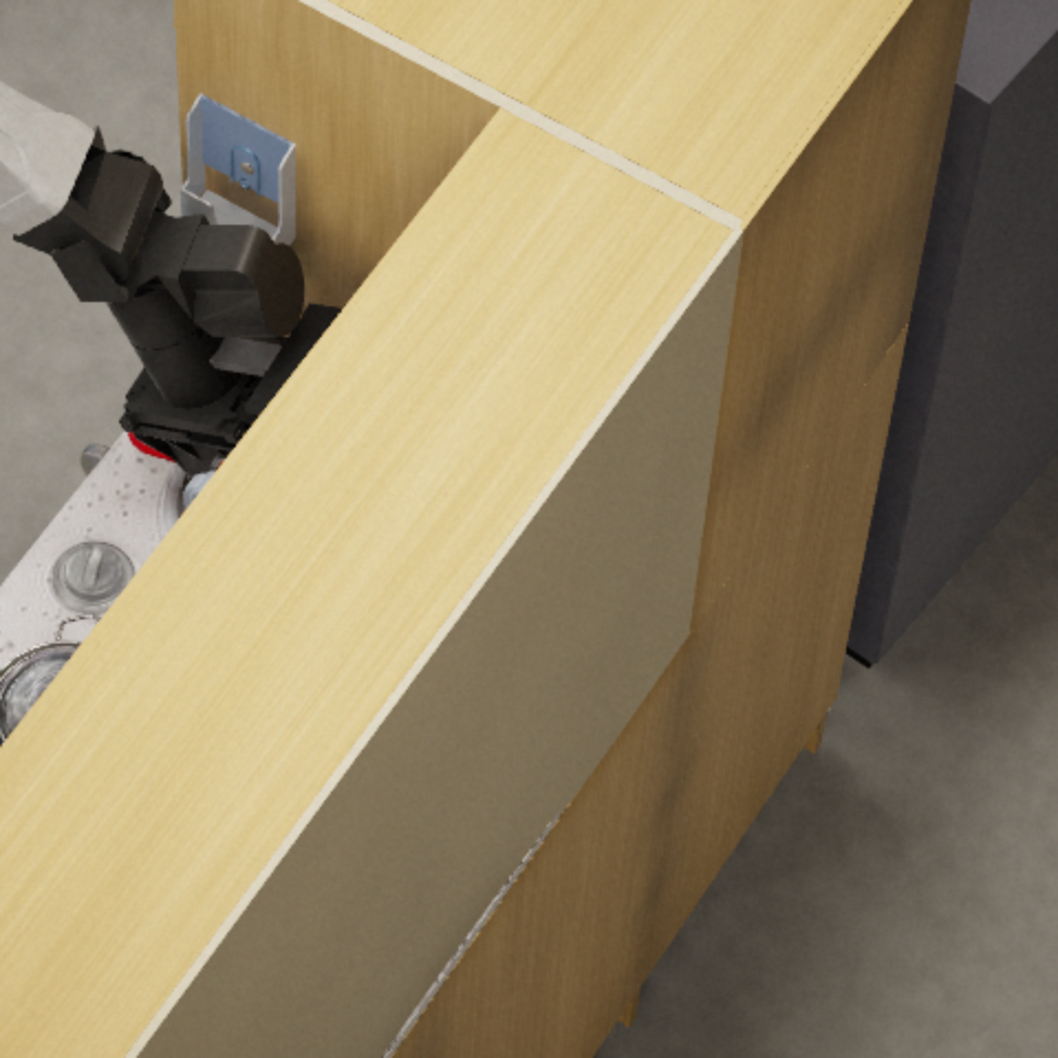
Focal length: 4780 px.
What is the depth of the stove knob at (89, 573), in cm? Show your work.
Real span: about 3.7 cm
Opposite edges: (64, 573), (122, 573)
Apparent span = 122 - 64 = 58 px
Distance = focal length * real span / apparent span = 4780 * 3.7 / 58 = 304.9 cm
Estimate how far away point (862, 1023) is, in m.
3.62
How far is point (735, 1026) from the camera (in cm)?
361.2
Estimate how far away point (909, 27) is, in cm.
280.6
